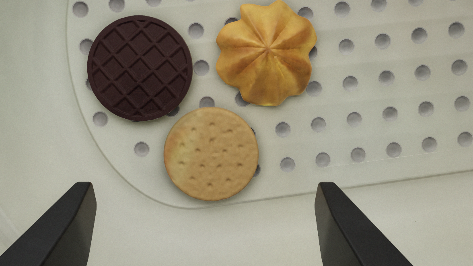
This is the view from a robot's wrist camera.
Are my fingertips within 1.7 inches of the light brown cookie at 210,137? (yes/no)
no
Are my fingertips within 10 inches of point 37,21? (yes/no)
yes
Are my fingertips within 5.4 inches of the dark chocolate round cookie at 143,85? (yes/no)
yes
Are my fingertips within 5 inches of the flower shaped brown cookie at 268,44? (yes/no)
yes
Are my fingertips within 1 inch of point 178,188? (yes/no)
no
